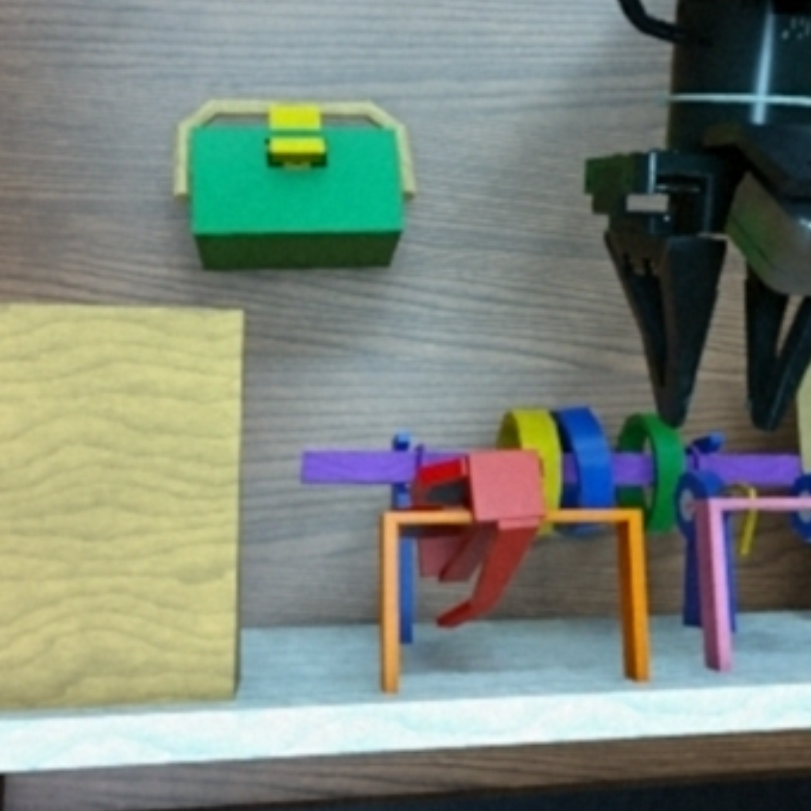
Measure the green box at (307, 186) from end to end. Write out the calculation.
Real size ≈ 12.8 cm
Opposite edges: (174, 186), (414, 186)
Apparent size = 414 - 174 = 240 px
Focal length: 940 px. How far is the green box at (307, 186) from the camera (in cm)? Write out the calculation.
Depth = focal length × real size / apparent size = 940 × 12.8 / 240 = 50.1 cm
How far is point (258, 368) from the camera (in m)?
0.55
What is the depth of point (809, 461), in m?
0.50
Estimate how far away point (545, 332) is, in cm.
58.2
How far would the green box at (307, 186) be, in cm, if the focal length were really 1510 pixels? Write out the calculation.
Depth = focal length × real size / apparent size = 1510 × 12.8 / 240 = 80.5 cm
